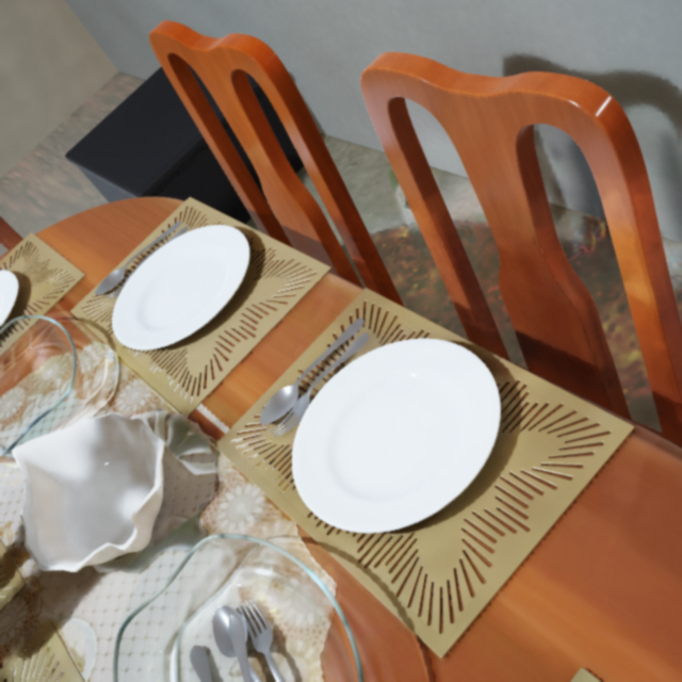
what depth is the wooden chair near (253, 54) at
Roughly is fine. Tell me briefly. 113 centimetres or so.
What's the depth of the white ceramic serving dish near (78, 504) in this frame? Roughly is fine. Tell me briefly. About 118 centimetres from the camera.
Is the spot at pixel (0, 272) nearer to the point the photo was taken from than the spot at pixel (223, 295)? no
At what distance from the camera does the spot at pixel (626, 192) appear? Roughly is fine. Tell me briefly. About 79 centimetres from the camera.
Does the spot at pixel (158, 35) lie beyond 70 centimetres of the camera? yes
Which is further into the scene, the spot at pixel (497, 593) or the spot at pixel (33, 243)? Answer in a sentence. That would be the spot at pixel (33, 243).
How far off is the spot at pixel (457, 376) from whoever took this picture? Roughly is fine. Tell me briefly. Roughly 100 centimetres.
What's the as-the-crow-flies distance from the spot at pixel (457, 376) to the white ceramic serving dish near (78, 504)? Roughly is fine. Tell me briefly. ~56 centimetres
